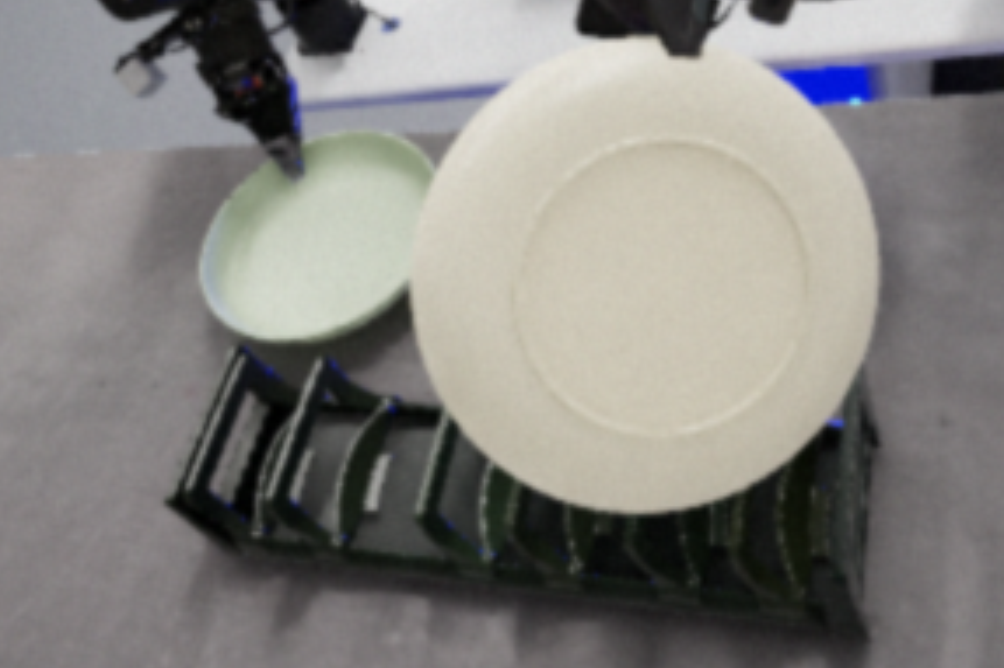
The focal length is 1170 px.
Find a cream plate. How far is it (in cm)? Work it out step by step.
Pixel: (711, 232)
Edges: (643, 34), (643, 514)
Apparent span = 514 - 34 = 480 px
Real span ≈ 19.1 cm
Depth = focal length * real span / apparent span = 1170 * 19.1 / 480 = 46.6 cm
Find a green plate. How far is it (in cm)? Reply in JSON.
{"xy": [271, 285], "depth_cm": 87.7}
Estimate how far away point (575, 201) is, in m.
0.449
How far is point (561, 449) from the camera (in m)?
0.460
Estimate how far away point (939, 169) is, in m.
0.739
